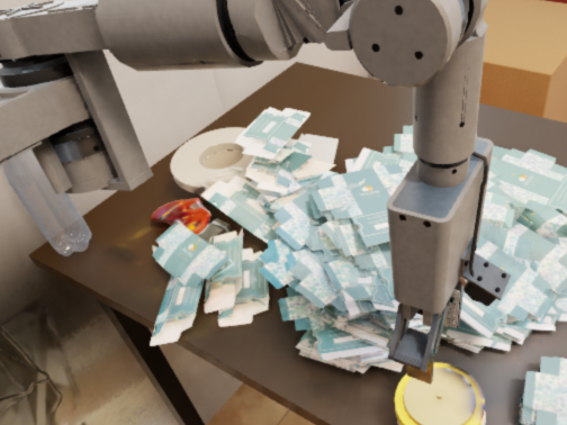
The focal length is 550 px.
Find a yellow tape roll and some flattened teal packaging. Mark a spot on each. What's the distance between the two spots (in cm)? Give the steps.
Yellow tape roll: pixel (435, 409), depth ≈ 56.9 cm
Flattened teal packaging: pixel (172, 310), depth ≈ 75.3 cm
Difference in the image plane ≈ 34.6 cm
Depth difference = 75.3 - 56.9 = 18.4 cm
Distance = sqrt(difference in the image plane^2 + depth difference^2) = sqrt(34.6^2 + 18.4^2) = 39.2 cm
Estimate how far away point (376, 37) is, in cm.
23.4
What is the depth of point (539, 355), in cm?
66.9
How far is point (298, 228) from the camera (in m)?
0.76
